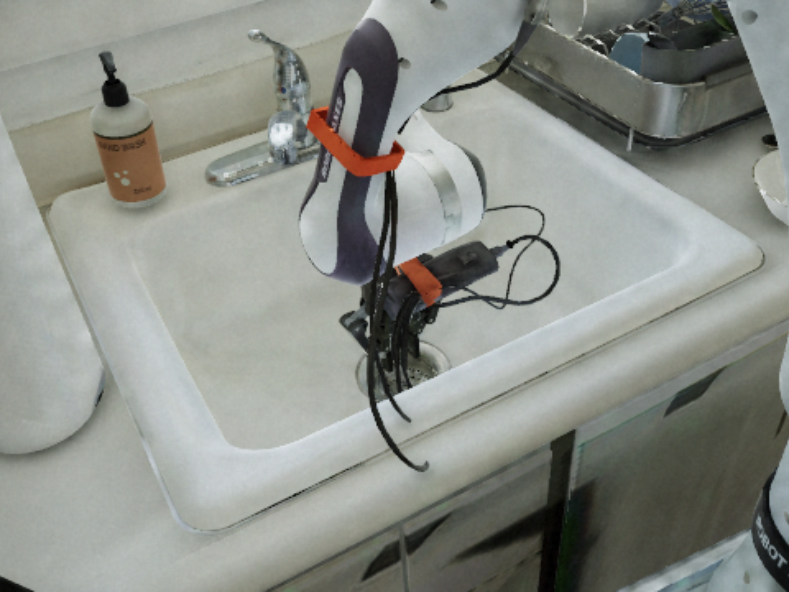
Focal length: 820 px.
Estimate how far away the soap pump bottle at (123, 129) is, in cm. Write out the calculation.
Actual span ≈ 18.0 cm
Edge pixels: (102, 51), (144, 206)
Span in the image = √((144 − 102)² + (206 − 51)²) = 161 px
Depth = focal length × actual span / span in the image = 820 × 18.0 / 161 = 91.7 cm
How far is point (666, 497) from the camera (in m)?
0.939
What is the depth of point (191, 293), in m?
1.033
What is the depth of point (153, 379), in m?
0.747
